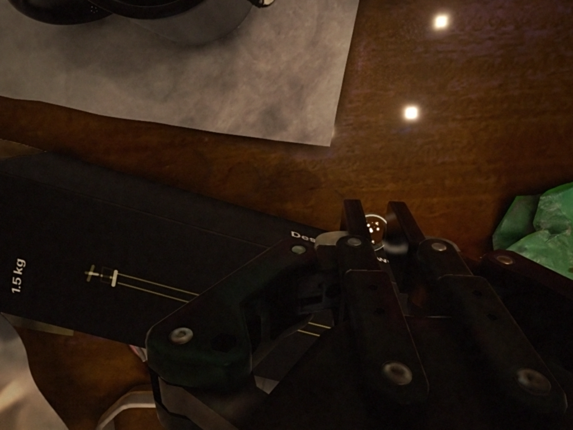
| the surface at (284, 382) depth (from camera) | 81 mm |
| depth margin the surface at (536, 183) over the surface at (26, 314) | 50 mm |
| the surface at (278, 11) camera depth | 242 mm |
| the surface at (466, 149) distance from viewpoint | 270 mm |
| depth reading for the surface at (66, 257) | 217 mm |
| straight-line distance the surface at (66, 257) to the surface at (284, 382) | 182 mm |
| the surface at (362, 154) depth estimate | 271 mm |
